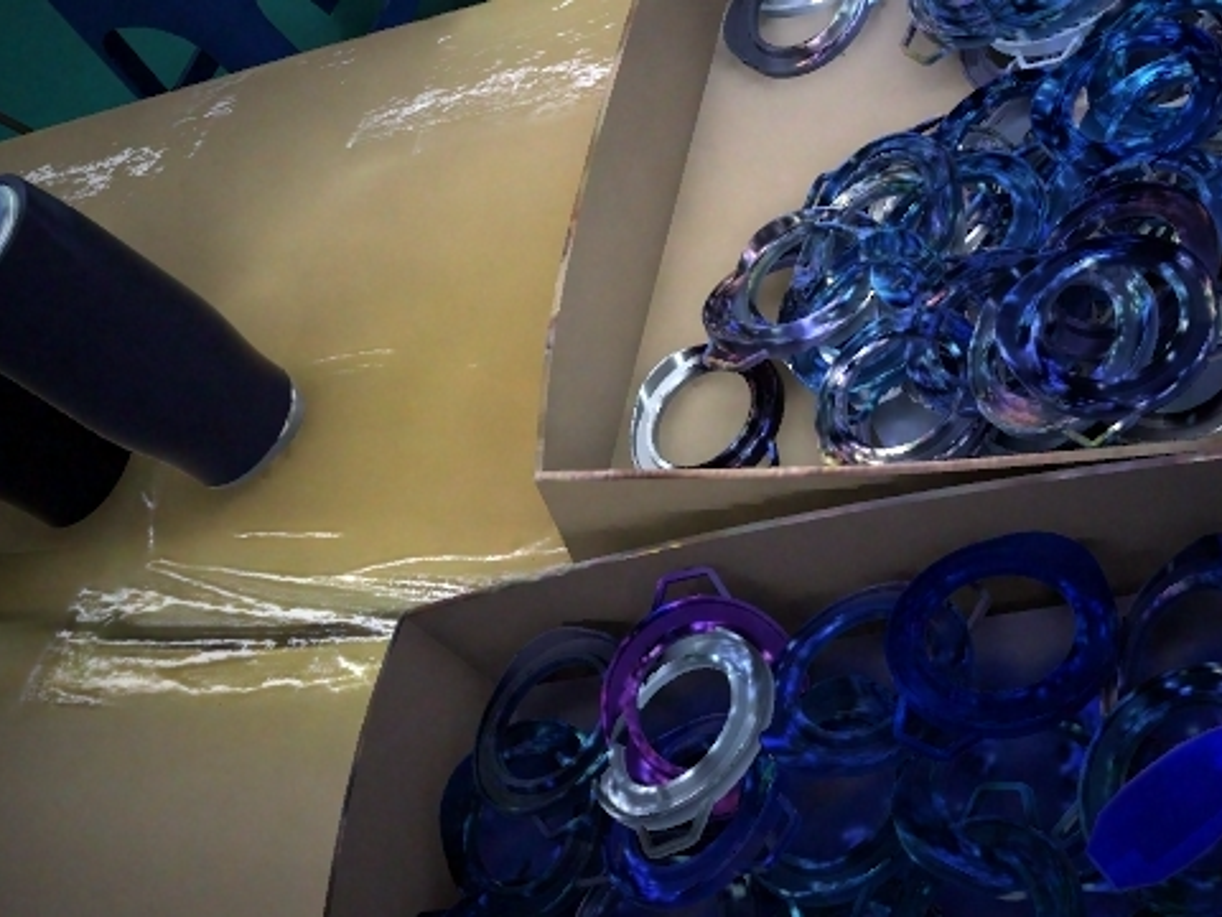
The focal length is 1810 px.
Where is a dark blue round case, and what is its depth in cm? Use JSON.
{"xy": [75, 324], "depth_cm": 77.8}
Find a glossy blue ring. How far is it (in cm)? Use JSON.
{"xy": [1151, 383], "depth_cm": 58.5}
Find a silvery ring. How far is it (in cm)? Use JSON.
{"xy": [747, 681], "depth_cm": 58.0}
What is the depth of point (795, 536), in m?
0.596
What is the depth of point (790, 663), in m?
0.583
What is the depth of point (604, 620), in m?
0.646
